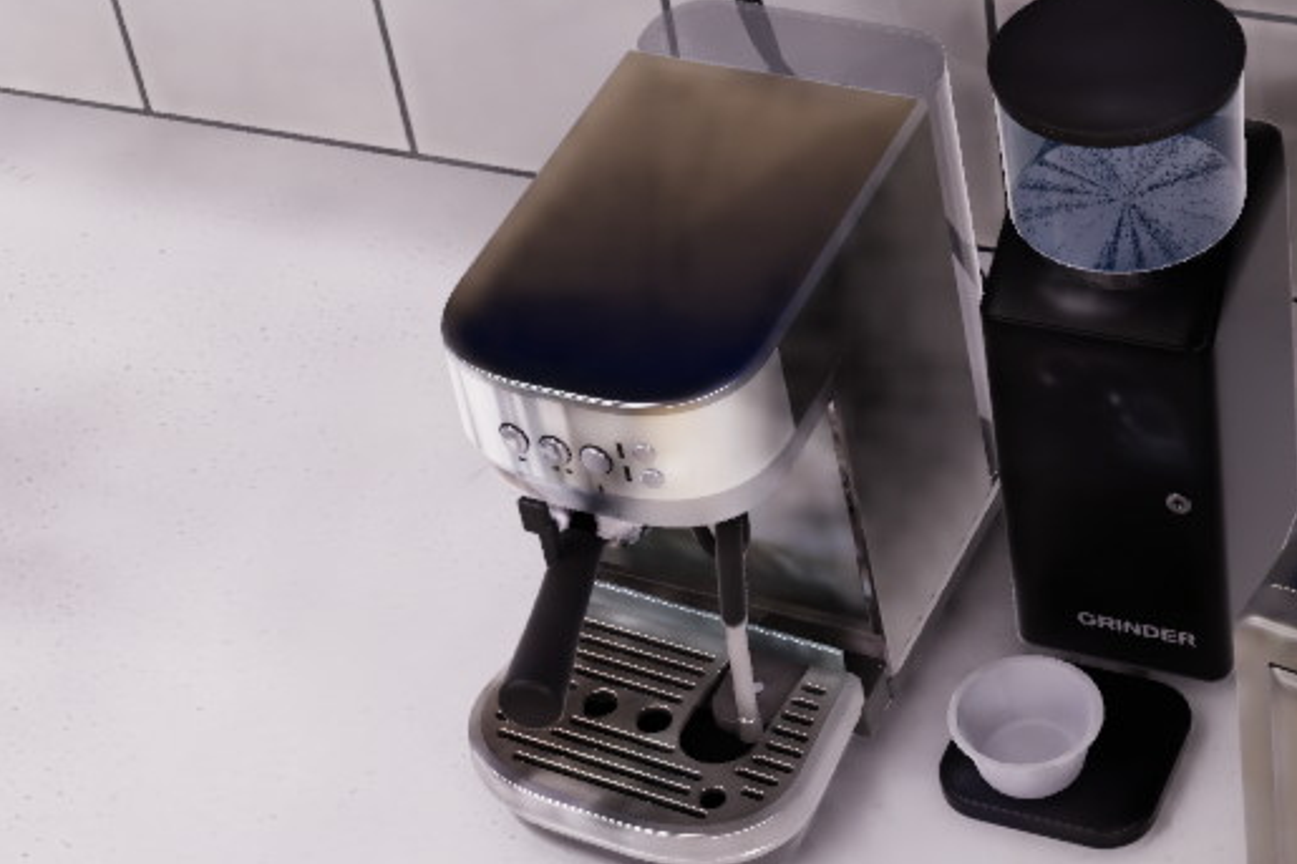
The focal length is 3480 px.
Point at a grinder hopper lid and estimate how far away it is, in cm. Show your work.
Location: (1066, 71)
Edge pixels: (987, 62), (1246, 62)
Size in the image = 1246 − 987 = 259 px
True size ≈ 11.9 cm
Distance = focal length × true size / size in the image = 3480 × 11.9 / 259 = 159.9 cm
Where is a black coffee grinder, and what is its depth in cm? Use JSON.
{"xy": [1129, 497], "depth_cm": 171.5}
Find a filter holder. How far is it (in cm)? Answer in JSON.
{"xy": [567, 600], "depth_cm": 162.7}
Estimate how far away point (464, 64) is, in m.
2.15
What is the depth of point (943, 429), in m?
1.80
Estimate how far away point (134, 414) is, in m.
2.09
